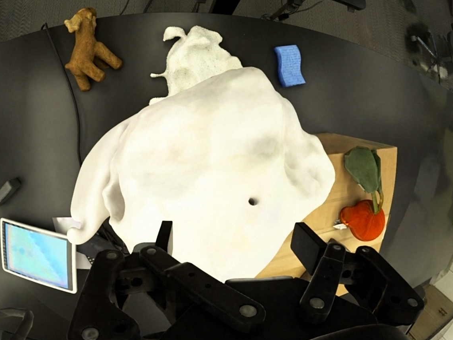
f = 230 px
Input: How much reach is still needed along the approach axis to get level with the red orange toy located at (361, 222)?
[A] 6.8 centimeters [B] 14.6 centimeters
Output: B
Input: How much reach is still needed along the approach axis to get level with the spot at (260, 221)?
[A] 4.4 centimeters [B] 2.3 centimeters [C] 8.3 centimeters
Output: C
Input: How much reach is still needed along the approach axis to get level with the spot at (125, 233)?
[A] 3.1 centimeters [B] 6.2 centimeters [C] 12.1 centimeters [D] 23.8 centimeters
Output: C
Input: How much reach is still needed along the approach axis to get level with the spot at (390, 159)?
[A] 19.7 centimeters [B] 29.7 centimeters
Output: A
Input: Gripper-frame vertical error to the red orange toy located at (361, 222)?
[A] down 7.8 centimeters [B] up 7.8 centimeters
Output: A
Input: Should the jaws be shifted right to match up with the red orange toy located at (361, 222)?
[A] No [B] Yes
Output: B
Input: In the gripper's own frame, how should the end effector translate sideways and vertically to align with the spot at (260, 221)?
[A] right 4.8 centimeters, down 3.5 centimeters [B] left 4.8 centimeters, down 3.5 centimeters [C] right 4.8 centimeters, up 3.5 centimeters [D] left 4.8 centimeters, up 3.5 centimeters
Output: A
